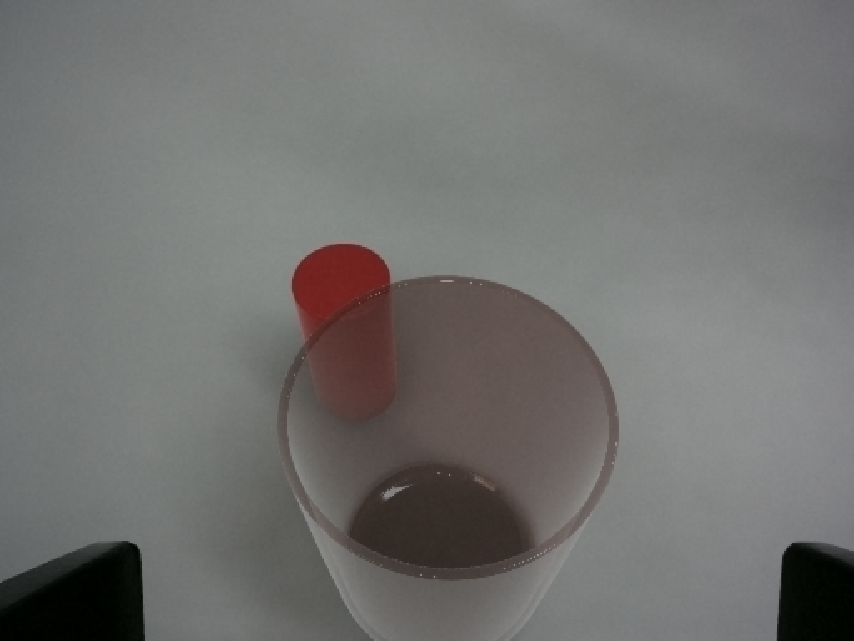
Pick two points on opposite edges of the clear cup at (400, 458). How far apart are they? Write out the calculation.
Real size ≈ 6.3 cm
Endpoints: (280, 458), (615, 458)
Size in the image = 615 − 280 = 335 px
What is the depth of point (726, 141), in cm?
32.9
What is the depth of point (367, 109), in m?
0.34
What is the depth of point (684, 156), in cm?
32.4
